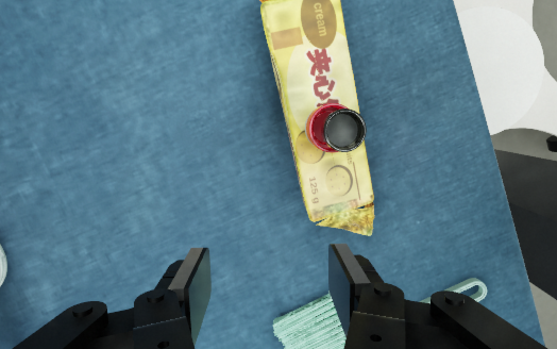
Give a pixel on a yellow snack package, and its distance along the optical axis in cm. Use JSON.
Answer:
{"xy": [308, 80], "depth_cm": 25.5}

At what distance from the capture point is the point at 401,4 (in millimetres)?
292

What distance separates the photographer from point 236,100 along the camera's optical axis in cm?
30.2

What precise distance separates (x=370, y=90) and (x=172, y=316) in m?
0.256

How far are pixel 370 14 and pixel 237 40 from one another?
110mm

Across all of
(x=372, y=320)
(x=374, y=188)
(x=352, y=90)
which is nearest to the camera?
(x=372, y=320)

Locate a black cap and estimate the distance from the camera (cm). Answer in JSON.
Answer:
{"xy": [340, 131], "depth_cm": 23.8}

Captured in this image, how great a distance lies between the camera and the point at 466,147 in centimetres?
31.5

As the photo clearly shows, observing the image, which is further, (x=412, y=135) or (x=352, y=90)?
(x=412, y=135)

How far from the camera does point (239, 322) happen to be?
34.0 cm

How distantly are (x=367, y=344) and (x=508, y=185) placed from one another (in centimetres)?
63.9

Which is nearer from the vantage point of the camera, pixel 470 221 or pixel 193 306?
pixel 193 306

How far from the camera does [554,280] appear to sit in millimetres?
515

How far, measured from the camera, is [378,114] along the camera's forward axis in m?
0.307

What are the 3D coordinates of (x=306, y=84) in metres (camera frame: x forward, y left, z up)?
(0.256, -0.020, 0.064)

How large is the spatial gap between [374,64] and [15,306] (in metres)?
0.387

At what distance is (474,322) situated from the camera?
9.2cm

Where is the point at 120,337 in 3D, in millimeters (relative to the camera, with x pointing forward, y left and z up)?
(99, 43, -44)

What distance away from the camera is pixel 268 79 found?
30.0 cm
